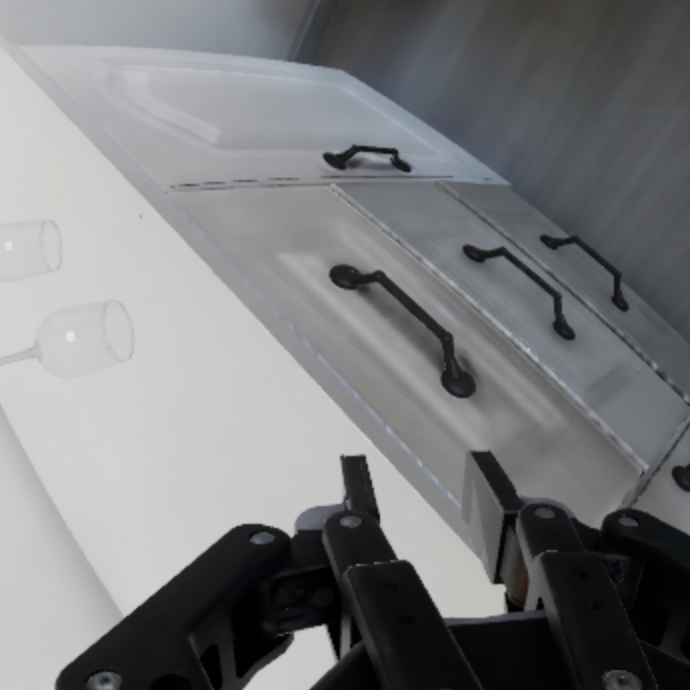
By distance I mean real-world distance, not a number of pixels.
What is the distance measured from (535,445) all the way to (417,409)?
94 mm

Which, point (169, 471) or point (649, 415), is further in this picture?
point (649, 415)

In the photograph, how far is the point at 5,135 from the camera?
0.58 metres

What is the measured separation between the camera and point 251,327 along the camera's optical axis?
1.180 feet

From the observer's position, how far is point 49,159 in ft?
1.67

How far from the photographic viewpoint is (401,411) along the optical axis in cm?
36.3

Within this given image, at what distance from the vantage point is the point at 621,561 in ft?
0.38

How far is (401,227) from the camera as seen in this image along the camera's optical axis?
58.3 centimetres

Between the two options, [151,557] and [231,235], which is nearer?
[231,235]

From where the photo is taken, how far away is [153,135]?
529 millimetres

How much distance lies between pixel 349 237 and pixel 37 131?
1.066 ft

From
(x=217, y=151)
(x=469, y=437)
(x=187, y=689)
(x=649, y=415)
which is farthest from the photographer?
(x=217, y=151)

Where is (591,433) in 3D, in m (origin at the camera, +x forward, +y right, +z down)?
(0.445, 0.193, 0.065)

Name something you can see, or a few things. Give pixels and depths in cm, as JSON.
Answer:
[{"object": "drawer", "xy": [441, 247], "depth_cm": 58.2}, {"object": "clear wine glass", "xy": [77, 331], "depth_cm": 41.9}]

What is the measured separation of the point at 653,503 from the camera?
409 mm

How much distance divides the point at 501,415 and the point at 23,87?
0.55 m

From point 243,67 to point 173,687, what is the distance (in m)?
0.88

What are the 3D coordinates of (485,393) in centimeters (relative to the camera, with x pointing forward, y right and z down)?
(41.8, 9.8, 3.3)
